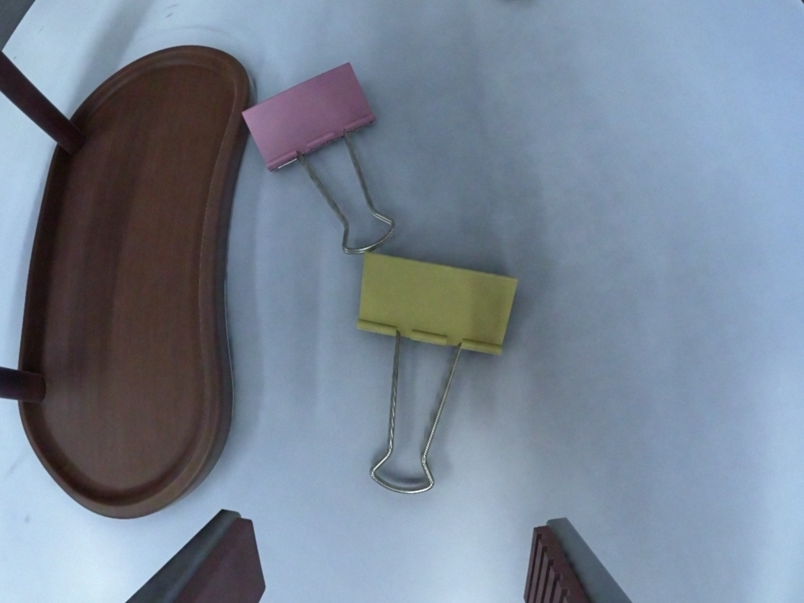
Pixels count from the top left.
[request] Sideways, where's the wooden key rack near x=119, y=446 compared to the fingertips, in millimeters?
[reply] left by 118 millimeters
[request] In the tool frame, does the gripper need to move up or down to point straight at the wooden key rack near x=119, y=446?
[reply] down
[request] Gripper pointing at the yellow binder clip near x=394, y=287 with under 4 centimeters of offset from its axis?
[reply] no
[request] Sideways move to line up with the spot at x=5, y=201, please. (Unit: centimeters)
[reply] left by 26.7 centimeters
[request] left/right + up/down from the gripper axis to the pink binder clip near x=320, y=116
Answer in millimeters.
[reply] left by 36 millimeters; up by 122 millimeters
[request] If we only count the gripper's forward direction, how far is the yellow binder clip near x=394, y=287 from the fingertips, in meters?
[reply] roughly 0.068 meters
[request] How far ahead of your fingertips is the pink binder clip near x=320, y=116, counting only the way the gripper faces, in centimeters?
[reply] roughly 9.5 centimeters
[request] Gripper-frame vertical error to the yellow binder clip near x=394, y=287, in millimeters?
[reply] up by 52 millimeters
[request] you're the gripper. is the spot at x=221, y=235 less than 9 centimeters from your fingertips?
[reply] no
